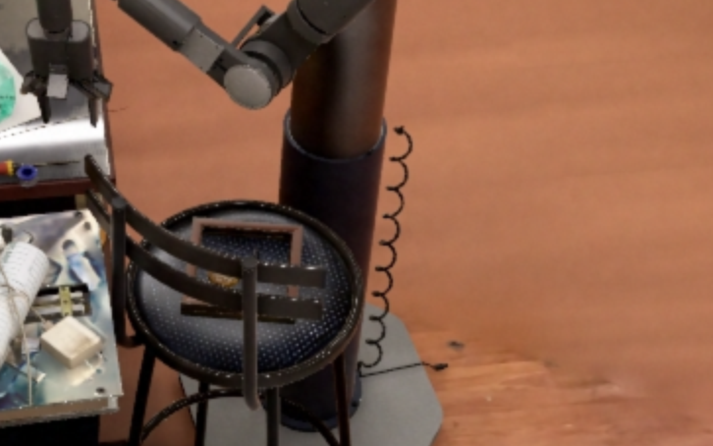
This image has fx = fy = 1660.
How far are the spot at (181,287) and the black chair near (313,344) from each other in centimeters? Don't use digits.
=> twenty-nine centimetres
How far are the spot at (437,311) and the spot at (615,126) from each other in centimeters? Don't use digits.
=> seventy-six centimetres
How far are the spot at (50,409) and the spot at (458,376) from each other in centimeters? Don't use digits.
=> one hundred forty-two centimetres
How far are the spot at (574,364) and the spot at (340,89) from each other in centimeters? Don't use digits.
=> one hundred twelve centimetres
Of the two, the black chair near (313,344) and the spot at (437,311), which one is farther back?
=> the spot at (437,311)
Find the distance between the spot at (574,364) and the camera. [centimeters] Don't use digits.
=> three hundred fifty-five centimetres
